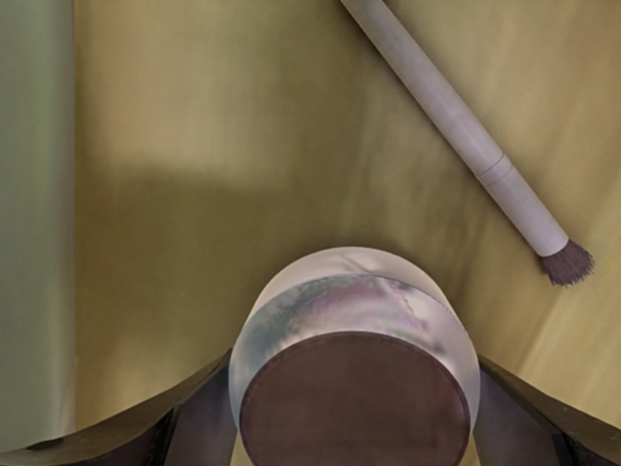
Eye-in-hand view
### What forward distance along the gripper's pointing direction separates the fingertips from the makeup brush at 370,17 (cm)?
It's 5.9 cm.

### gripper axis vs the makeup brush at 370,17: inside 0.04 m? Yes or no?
no

